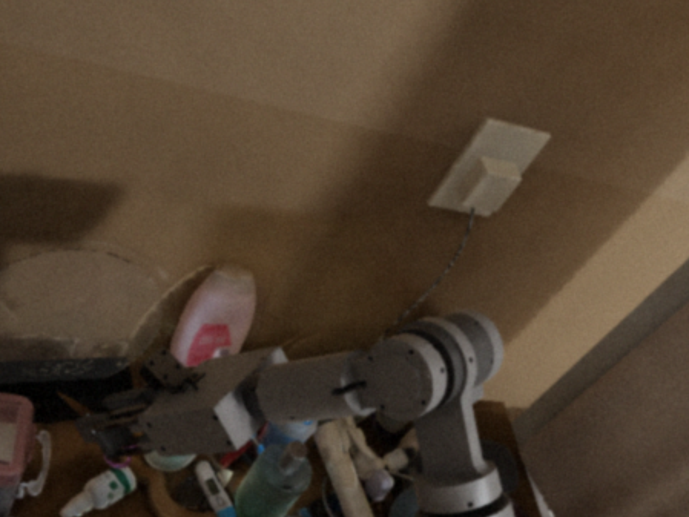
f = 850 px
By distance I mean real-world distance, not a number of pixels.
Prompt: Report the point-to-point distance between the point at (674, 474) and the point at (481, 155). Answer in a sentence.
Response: The point at (674, 474) and the point at (481, 155) sit about 41.9 centimetres from each other.

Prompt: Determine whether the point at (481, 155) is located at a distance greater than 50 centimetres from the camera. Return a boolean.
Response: true

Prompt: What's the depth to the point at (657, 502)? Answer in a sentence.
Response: Measured from the camera, the point at (657, 502) is 94.5 centimetres away.

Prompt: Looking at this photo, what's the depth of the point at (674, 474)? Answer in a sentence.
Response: The estimated depth of the point at (674, 474) from the camera is 92.4 centimetres.

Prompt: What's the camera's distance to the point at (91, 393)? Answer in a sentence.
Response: The camera is separated from the point at (91, 393) by 89.1 centimetres.

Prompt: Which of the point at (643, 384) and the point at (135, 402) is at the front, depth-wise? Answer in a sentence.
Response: In the depth comparison of the point at (643, 384) and the point at (135, 402), the closer one is the point at (135, 402).

